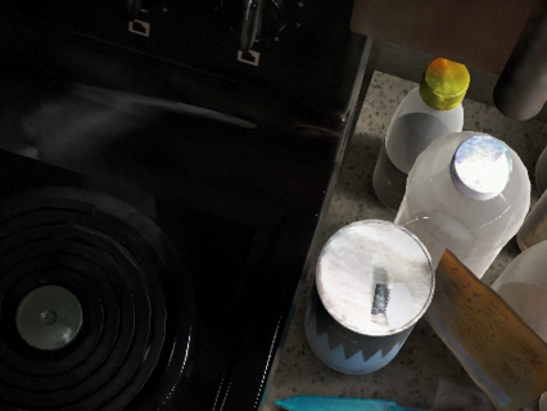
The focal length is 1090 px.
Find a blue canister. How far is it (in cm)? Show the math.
Pixel: (365, 289)
Endpoints: (316, 263), (413, 328)
Span in pixels = √((413 - 316)² + (328 - 263)²) = 117 px
Actual span ≈ 8.1 cm
Depth = focal length · actual span / span in pixels = 1090 · 8.1 / 117 = 75.5 cm
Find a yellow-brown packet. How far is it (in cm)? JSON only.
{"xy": [500, 351], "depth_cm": 78.3}
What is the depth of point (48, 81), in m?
0.87
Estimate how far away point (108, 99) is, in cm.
86.5
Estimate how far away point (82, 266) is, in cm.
83.1
